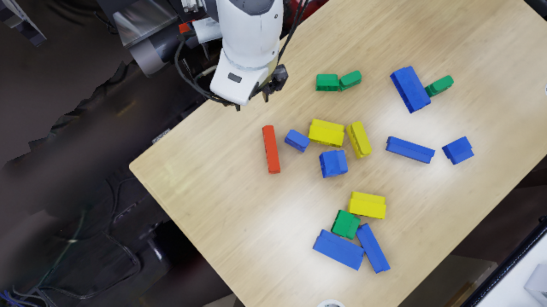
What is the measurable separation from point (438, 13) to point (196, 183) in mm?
882

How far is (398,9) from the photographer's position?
3.760 ft

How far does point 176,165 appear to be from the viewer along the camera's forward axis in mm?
1038

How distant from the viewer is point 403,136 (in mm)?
1073

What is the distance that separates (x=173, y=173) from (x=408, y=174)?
650mm

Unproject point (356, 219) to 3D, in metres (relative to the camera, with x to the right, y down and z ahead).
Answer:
(0.220, 0.175, 0.996)

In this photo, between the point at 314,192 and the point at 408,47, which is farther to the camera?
the point at 408,47

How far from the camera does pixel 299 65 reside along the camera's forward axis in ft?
3.619

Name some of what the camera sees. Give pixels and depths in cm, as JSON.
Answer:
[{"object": "green block", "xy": [348, 228], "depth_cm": 98.9}, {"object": "long blue block", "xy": [419, 152], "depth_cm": 103.4}, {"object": "yellow block", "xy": [369, 204], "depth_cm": 100.3}, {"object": "red block", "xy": [270, 147], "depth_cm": 99.6}]

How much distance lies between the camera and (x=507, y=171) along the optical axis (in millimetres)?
1063

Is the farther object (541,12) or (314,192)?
(541,12)

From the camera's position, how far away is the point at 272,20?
0.479 meters

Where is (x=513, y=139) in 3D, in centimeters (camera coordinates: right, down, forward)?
(68.6, -4.0, 108.1)

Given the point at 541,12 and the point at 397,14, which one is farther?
the point at 541,12

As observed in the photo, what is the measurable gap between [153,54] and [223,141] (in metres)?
0.323

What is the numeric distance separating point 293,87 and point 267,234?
424 mm

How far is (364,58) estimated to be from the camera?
1113 millimetres

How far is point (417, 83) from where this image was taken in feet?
3.517
